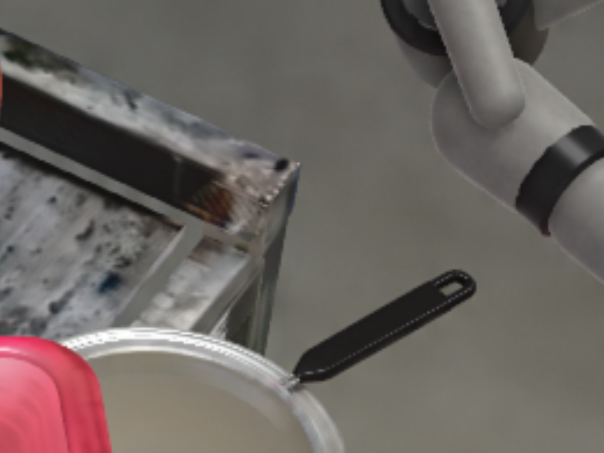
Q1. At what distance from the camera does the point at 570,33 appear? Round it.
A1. About 14 ft

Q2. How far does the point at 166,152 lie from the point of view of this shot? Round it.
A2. About 14 ft

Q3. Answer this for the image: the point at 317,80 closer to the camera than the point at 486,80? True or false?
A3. False

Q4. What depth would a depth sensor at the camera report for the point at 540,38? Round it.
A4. About 11 ft

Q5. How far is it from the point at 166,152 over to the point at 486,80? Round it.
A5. About 3 ft

